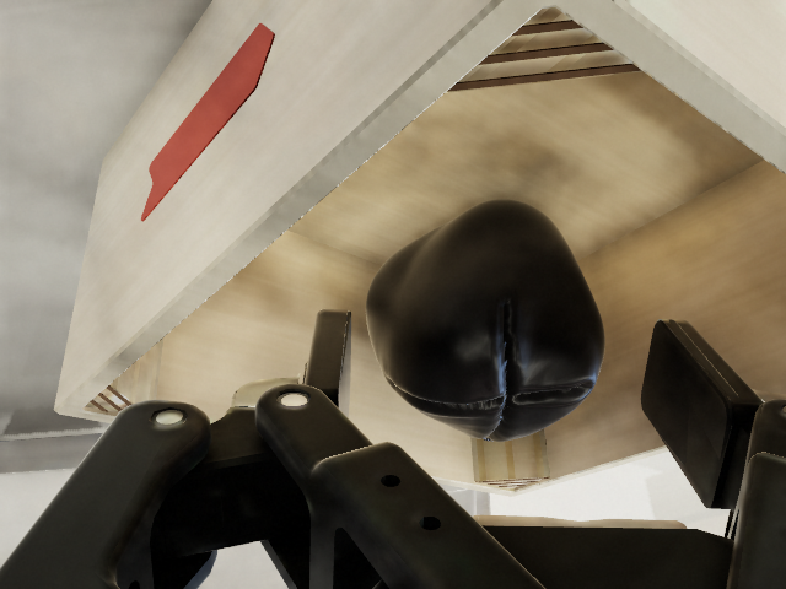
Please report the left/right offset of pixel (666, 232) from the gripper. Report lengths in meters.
The arm's lateral step to align the jaws with pixel (666, 232) is 0.051 meters to the right.

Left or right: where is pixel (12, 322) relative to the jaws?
With respect to the fingers, pixel (12, 322) is located on the left.

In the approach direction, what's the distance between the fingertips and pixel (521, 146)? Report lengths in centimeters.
Counting only the direction the gripper points, pixel (521, 146) is ahead of the jaw tips by 2.2 centimeters.

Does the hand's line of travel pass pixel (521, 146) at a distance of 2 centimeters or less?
no

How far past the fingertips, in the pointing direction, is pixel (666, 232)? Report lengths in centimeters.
Along where the gripper points, the separation between its tips and pixel (666, 232) is 3.6 centimeters.

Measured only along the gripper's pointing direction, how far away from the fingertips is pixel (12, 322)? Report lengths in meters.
Along where the gripper points, the separation between its tips and pixel (12, 322) is 0.082 meters.

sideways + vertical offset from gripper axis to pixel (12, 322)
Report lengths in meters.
The alignment correction needed for pixel (12, 322) in the end effector's frame is 0.148 meters to the left and 0.030 meters down.

